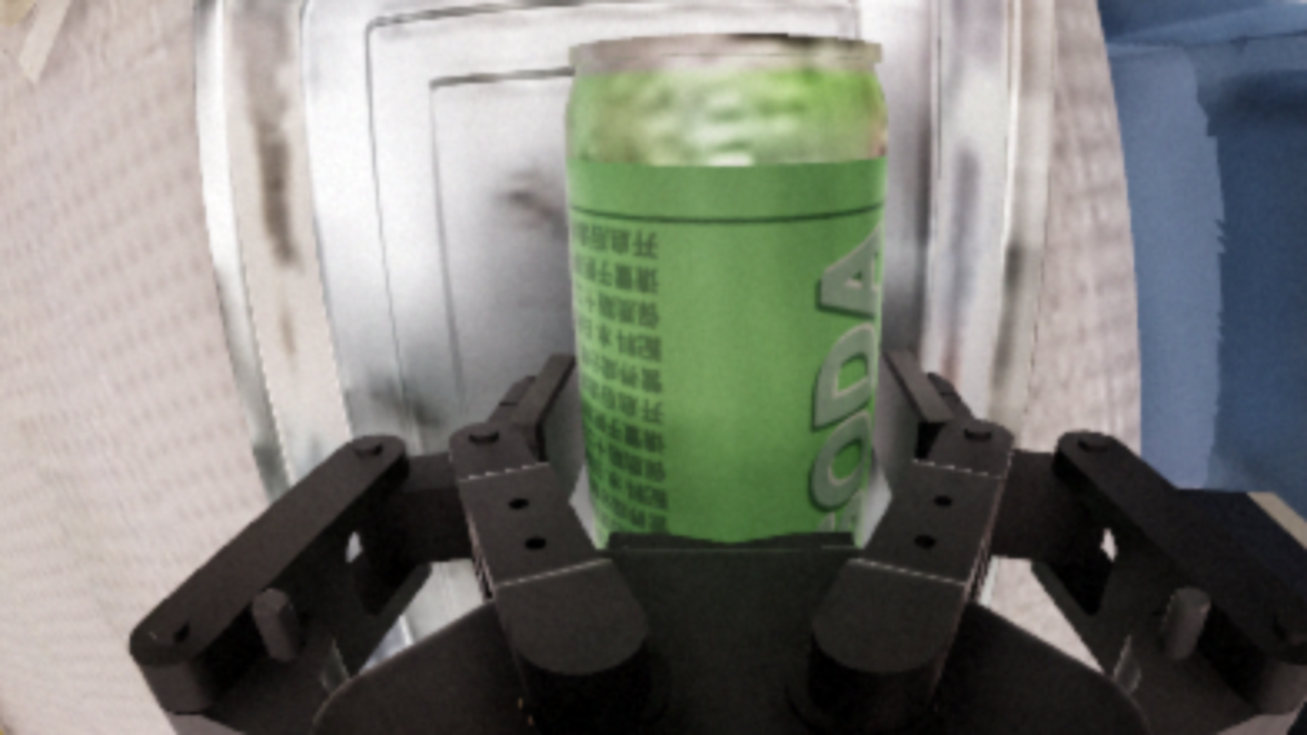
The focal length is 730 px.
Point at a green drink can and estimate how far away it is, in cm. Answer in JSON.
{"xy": [686, 194], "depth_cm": 9.9}
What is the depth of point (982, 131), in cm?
13.9
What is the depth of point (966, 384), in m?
0.15
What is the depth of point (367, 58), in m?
0.15
